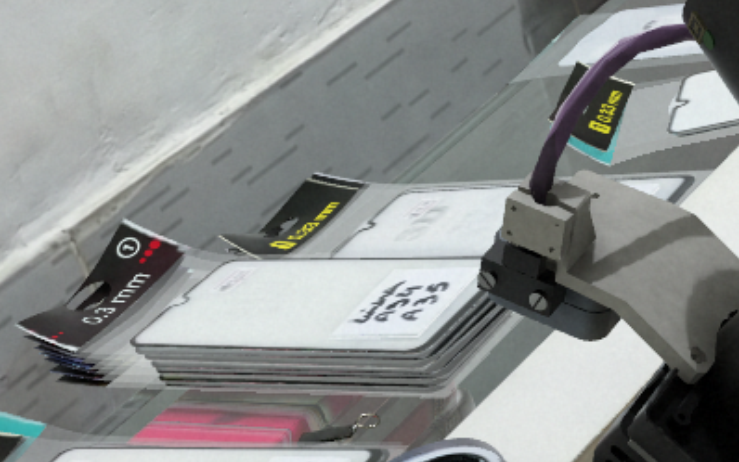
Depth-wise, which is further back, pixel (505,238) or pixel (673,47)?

Pixel (673,47)

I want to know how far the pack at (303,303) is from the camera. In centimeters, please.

About 91.9 centimeters

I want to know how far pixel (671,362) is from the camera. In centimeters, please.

About 66.0 centimeters

